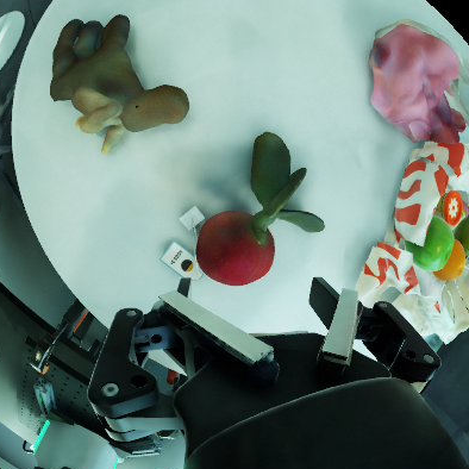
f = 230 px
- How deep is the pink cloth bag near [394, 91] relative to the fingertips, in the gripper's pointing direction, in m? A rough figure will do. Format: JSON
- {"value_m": 0.07}
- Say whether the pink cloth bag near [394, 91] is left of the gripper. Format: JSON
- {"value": false}
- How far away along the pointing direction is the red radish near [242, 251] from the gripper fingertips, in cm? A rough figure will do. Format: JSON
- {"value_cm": 5}
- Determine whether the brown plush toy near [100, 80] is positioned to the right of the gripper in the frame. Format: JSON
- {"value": false}
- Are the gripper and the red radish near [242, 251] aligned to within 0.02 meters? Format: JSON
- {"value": true}
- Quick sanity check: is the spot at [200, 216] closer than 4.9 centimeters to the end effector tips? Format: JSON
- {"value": false}
